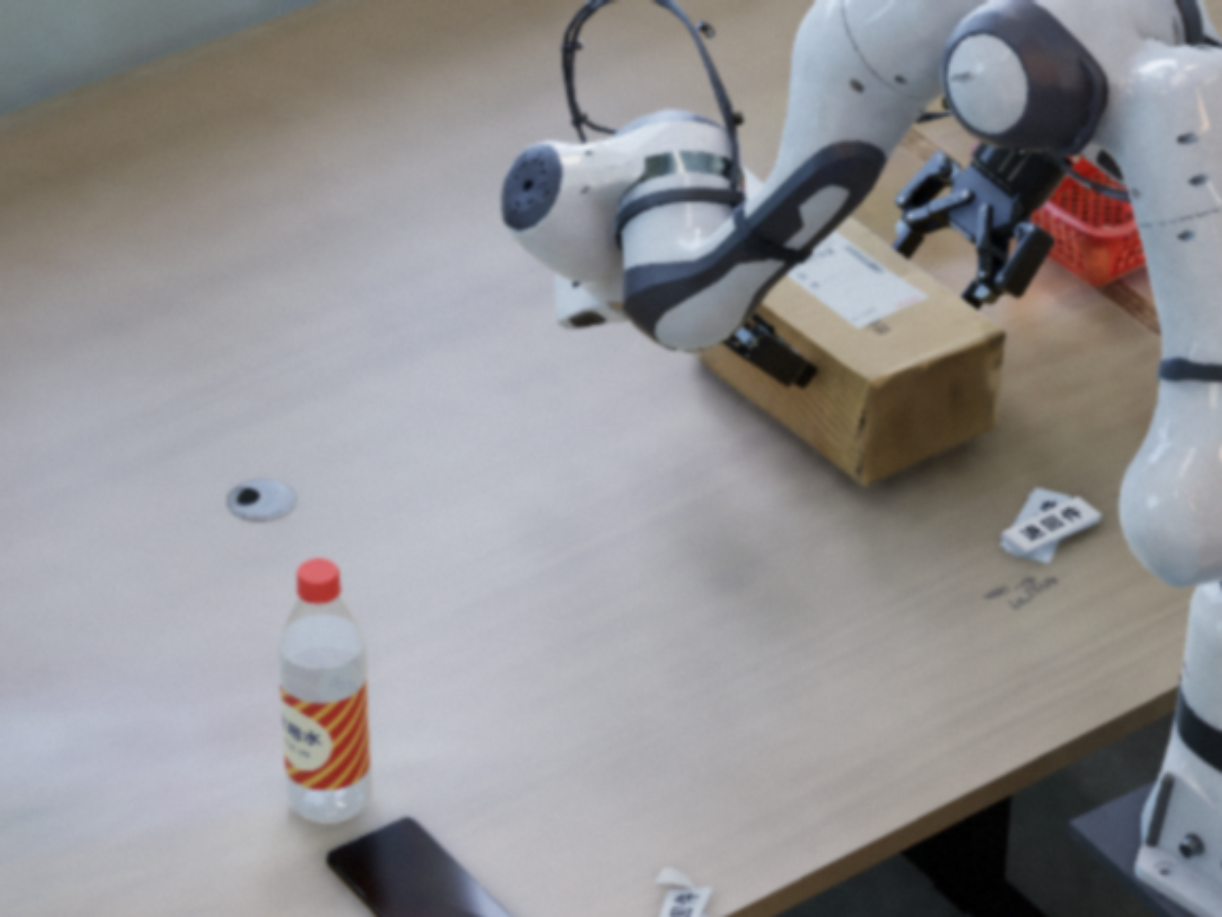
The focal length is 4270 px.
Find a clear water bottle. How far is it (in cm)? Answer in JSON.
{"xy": [334, 729], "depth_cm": 307.6}
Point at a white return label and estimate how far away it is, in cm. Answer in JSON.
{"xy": [1066, 514], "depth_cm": 344.0}
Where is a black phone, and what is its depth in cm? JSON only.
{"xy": [382, 867], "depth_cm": 309.5}
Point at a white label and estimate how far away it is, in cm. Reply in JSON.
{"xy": [686, 913], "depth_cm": 307.1}
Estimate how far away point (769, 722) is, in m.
3.245
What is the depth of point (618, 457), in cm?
349.3
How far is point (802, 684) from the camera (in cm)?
328.1
